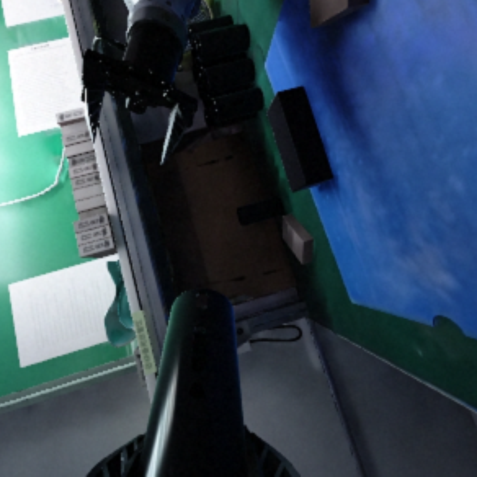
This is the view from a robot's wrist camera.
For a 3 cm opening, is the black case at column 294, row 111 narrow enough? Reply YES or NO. NO
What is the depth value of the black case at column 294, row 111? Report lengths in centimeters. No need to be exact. approx. 39 cm
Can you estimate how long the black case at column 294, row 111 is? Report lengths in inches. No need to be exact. approx. 6 in
